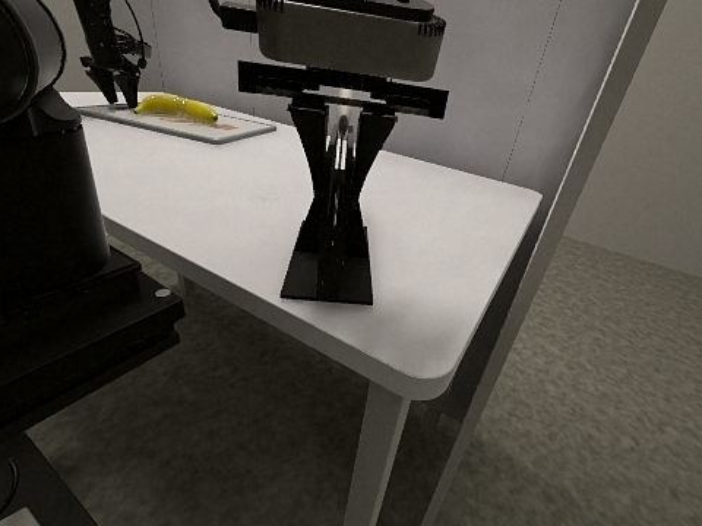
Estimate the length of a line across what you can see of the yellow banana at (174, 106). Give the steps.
True size ≈ 17.4 cm
Edges: (140, 102), (216, 112)
Apparent size = sqrt((216 - 140)^2 + (112 - 102)^2) = 77 px
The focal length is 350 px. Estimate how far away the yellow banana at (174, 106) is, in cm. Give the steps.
Distance from the camera = focal length * true size / apparent size = 350 * 17.4 / 77 = 79.1 cm
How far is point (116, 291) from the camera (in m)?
0.224
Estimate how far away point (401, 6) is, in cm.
15.8
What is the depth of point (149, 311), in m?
0.222
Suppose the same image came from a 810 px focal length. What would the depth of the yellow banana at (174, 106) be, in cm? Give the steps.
Distance from the camera = focal length * true size / apparent size = 810 * 17.4 / 77 = 183.0 cm
